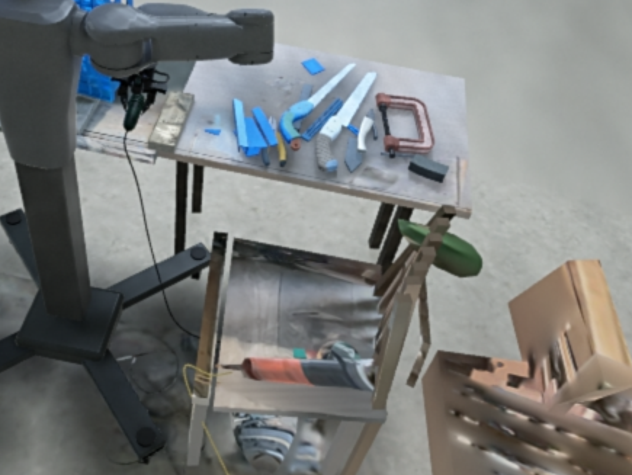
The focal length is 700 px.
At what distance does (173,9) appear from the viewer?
156.2cm

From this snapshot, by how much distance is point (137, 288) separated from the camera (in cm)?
233.5

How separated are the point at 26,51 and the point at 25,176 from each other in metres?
0.401

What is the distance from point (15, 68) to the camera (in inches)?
54.64

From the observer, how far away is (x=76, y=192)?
179.2cm

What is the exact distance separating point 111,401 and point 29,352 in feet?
1.018

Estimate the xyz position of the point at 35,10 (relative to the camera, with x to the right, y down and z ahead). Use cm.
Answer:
(-55.1, -44.5, 132.1)

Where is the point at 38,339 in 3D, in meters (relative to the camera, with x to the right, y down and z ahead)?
(-0.858, 0.314, 2.126)

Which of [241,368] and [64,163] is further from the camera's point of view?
[241,368]

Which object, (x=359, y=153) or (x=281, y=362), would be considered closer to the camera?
(x=281, y=362)

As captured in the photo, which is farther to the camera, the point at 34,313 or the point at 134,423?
the point at 34,313

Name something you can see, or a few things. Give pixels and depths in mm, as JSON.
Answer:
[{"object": "blue handled hand saw", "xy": [295, 111], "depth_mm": 1936}, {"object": "pruning saw", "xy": [330, 161], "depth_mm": 1858}]

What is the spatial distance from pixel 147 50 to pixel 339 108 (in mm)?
728

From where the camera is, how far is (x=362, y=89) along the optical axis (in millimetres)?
2100

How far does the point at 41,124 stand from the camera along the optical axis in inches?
59.22

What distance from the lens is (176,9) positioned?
1.559m

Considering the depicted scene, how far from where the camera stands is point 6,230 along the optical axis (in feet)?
7.857

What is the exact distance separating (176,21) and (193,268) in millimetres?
1177
